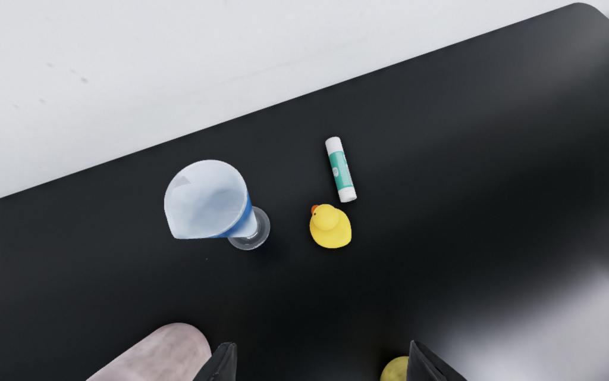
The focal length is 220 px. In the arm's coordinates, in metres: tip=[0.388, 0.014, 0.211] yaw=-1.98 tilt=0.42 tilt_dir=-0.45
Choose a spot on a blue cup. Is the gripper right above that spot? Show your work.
Blue cup: at (229, 214)
Where the gripper would land: (310, 302)
Gap right in the image ≈ -0.083 m
Gap up in the image ≈ 0.087 m
Image right, in the arm's axes = (cos(yaw), sin(yaw)) = (cos(-1.98), sin(-1.98)) = (-0.398, -0.917)
Image up, in the arm's axes = (-sin(yaw), cos(yaw)) = (0.917, -0.398)
Move = gap right × image right + gap up × image up = -0.083 × (-0.398, -0.917) + 0.087 × (0.917, -0.398) = (0.113, 0.041) m
Goal = tip + move = (0.388, 0.014) + (0.113, 0.041) = (0.501, 0.055) m
Length of the move = √(0.113² + 0.041²) = 0.120 m
Lined up (within 0.02 m)? 0.120 ≥ 0.02, so no
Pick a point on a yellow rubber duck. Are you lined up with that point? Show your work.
Yellow rubber duck: at (323, 218)
Where the gripper would land: (310, 302)
Gap right in the image ≈ 0.011 m
Gap up in the image ≈ 0.082 m
Image right, in the arm's axes = (cos(yaw), sin(yaw)) = (cos(-1.98), sin(-1.98)) = (-0.398, -0.917)
Image up, in the arm's axes = (-sin(yaw), cos(yaw)) = (0.917, -0.398)
Move = gap right × image right + gap up × image up = 0.011 × (-0.398, -0.917) + 0.082 × (0.917, -0.398) = (0.071, -0.043) m
Goal = tip + move = (0.388, 0.014) + (0.071, -0.043) = (0.459, -0.029) m
Length of the move = √(0.071² + (-0.043)²) = 0.083 m
Lined up (within 0.02 m)? 0.083 ≥ 0.02, so no
